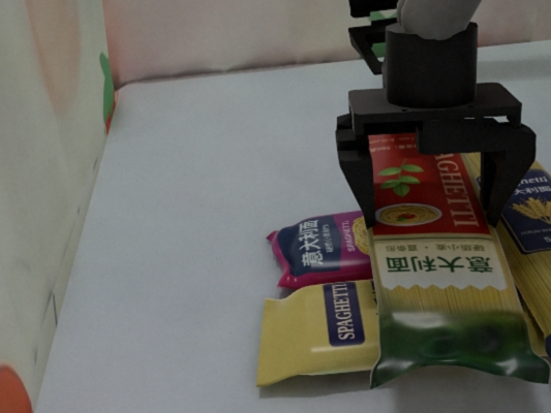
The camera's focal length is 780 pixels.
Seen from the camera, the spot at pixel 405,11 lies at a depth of 46 cm.
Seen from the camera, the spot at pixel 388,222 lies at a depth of 52 cm.
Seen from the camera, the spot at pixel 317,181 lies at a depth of 75 cm.
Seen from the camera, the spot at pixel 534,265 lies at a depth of 50 cm.
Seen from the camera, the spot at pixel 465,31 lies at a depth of 46 cm.
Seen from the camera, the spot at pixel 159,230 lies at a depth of 69 cm.
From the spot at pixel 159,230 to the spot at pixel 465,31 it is 34 cm.
